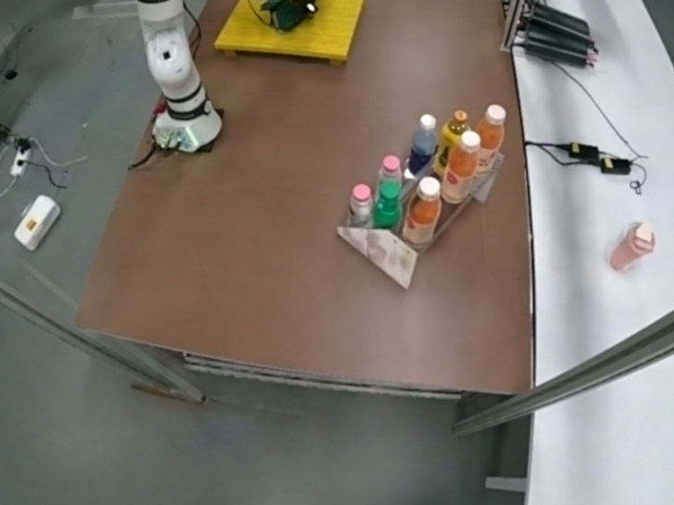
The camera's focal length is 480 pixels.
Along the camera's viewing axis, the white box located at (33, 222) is 2.05 m out.
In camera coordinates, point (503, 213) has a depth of 1.27 m.
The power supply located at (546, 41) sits 1.51 m from the camera.
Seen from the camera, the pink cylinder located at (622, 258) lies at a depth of 1.13 m.
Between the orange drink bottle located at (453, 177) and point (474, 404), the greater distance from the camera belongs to point (474, 404).
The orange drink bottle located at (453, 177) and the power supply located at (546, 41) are 0.94 m apart.
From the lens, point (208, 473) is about 1.65 m away.
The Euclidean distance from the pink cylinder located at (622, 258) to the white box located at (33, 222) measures 2.43 m.
